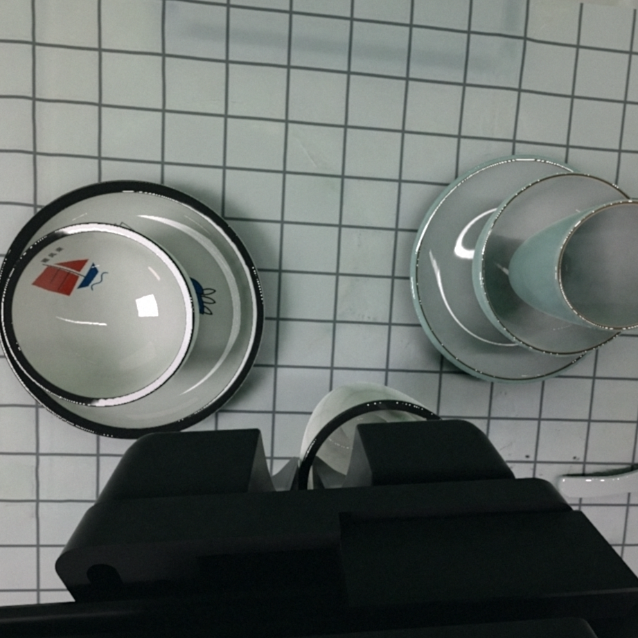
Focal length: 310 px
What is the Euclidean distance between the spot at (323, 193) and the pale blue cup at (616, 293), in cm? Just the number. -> 21.5
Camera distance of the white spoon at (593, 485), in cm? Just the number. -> 27.8
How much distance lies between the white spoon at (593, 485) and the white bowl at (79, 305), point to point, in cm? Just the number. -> 44.2
